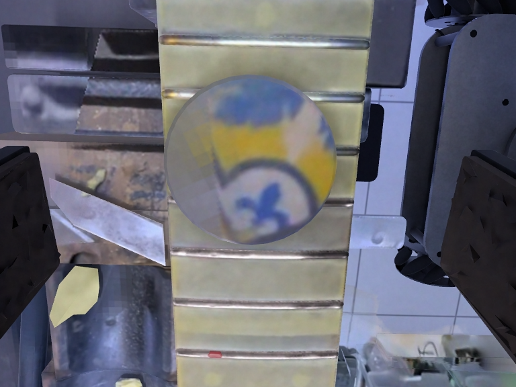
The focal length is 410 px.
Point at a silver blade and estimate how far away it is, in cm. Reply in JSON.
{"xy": [103, 215], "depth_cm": 17.4}
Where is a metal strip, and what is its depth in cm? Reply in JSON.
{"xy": [367, 234], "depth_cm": 18.2}
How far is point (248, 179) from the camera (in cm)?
10.3
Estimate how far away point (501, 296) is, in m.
0.065
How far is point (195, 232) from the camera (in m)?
0.120
